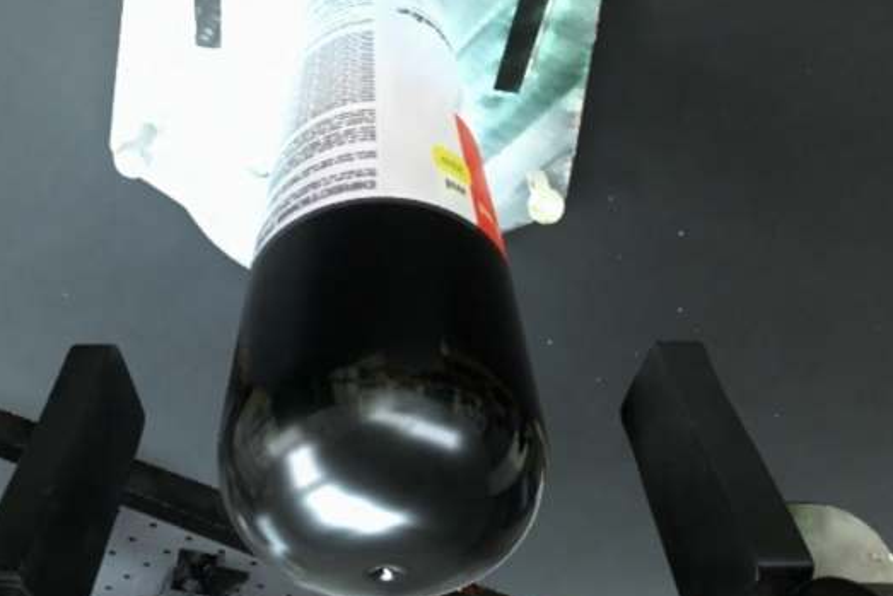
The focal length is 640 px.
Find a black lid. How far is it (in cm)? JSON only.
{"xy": [403, 332], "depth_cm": 8.8}
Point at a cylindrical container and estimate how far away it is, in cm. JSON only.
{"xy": [344, 130], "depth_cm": 13.0}
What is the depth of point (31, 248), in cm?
31.9
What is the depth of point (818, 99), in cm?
27.1
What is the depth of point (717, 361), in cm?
38.3
